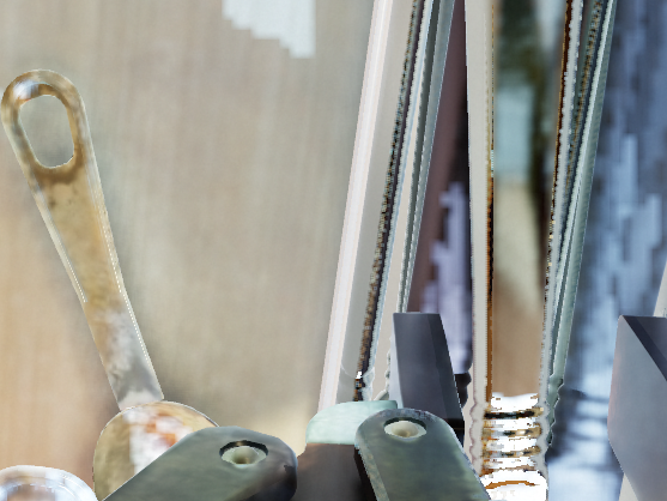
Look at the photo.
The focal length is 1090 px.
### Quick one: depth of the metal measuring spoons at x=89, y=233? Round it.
roughly 21 cm

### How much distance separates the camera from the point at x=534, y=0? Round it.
roughly 17 cm

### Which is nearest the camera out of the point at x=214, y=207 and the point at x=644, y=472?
the point at x=644, y=472

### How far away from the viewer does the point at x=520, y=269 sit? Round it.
roughly 19 cm

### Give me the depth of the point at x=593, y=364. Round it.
roughly 20 cm

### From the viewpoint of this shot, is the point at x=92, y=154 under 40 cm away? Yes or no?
yes

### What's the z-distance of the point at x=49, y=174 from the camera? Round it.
roughly 21 cm

